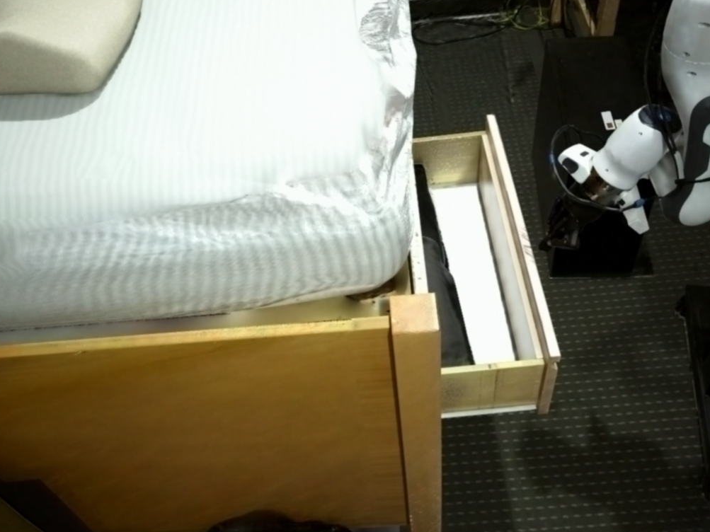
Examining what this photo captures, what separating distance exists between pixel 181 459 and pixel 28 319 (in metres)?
0.363

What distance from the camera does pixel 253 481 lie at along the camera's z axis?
4.411 feet

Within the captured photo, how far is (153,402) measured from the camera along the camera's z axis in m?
1.111

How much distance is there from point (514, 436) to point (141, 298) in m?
1.209

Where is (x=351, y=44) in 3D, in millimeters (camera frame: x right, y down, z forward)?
(-5, -313, 1060)

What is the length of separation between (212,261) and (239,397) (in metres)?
0.245

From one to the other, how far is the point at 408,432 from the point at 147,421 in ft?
1.322

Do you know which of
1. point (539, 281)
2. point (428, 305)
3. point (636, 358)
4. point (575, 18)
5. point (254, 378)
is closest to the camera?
point (428, 305)

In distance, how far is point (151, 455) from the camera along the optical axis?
1251mm

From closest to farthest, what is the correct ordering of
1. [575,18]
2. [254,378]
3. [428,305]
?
[428,305] < [254,378] < [575,18]

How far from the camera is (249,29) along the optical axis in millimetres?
1074

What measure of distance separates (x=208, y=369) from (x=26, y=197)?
0.328m

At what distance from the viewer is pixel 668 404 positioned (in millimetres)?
1949

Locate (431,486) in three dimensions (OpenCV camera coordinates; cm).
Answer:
(13.5, 39.1, 132.8)

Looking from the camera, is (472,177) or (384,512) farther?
(472,177)

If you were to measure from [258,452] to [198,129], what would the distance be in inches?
22.40

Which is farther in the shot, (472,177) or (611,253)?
(611,253)

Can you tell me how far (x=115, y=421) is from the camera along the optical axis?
1.155 meters

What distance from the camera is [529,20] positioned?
3.045 meters

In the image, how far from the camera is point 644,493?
5.941 feet

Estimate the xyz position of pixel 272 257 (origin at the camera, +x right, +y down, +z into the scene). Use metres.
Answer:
(-0.107, -0.012, 0.972)

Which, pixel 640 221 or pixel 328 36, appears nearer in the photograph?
pixel 328 36

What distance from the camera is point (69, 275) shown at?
3.210ft
